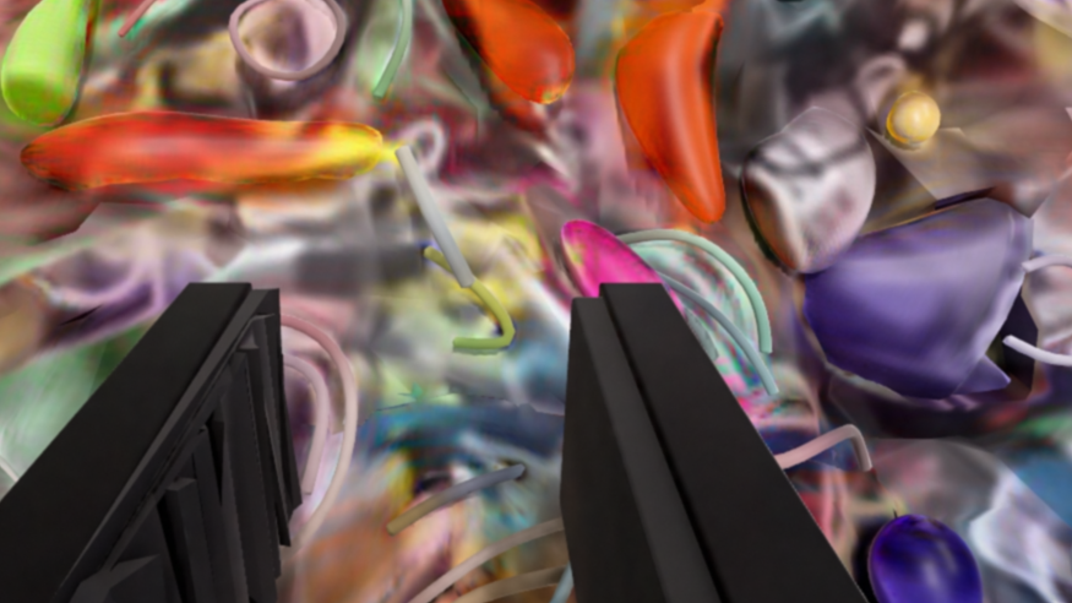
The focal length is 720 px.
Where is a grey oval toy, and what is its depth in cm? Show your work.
Pixel: (831, 161)
Endpoints: (778, 133), (851, 243)
Span in pixels = sqrt((851 - 778)^2 + (243 - 133)^2) = 132 px
Actual span ≈ 2.7 cm
Depth = focal length * actual span / span in pixels = 720 * 2.7 / 132 = 14.7 cm
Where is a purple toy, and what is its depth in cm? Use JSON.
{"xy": [923, 297], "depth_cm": 14.0}
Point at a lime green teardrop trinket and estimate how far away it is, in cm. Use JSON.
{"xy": [53, 85], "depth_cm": 12.7}
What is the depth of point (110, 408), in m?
0.05
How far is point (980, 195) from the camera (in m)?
0.15
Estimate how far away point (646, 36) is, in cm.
14.7
